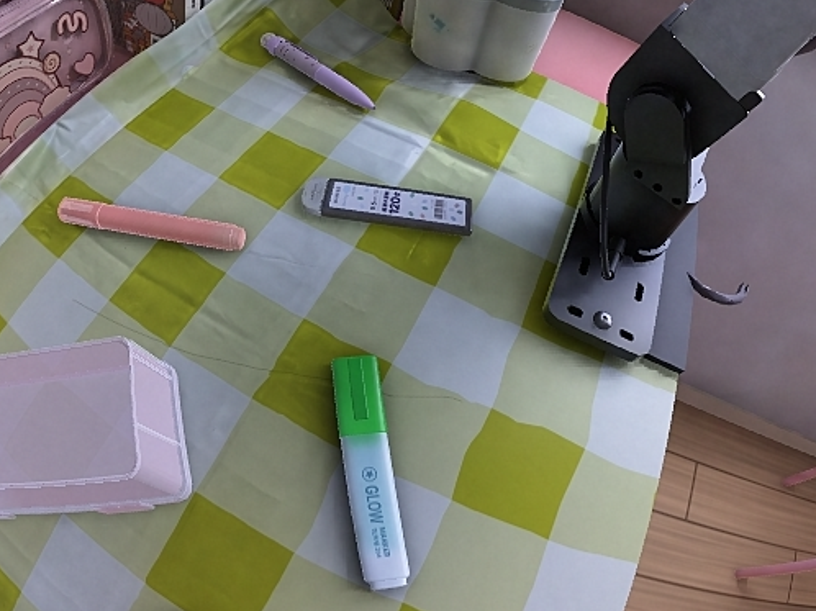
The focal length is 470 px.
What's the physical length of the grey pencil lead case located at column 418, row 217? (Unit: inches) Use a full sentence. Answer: The estimate for the length of the grey pencil lead case located at column 418, row 217 is 4.3 in.
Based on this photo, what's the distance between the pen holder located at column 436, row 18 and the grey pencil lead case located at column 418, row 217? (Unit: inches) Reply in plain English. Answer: Straight-line distance, the pen holder located at column 436, row 18 to the grey pencil lead case located at column 418, row 217: 7.0 in.
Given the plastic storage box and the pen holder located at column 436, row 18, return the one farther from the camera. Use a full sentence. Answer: Looking at the plastic storage box and the pen holder located at column 436, row 18, the one further back is the pen holder.
